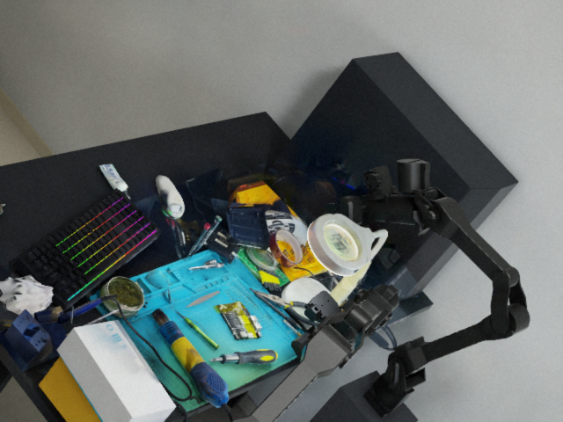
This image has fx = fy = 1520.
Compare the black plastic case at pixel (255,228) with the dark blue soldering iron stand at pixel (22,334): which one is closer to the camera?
The dark blue soldering iron stand.
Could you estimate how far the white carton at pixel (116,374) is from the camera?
Approximately 2.5 m.
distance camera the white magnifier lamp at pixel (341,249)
Approximately 3.0 m.
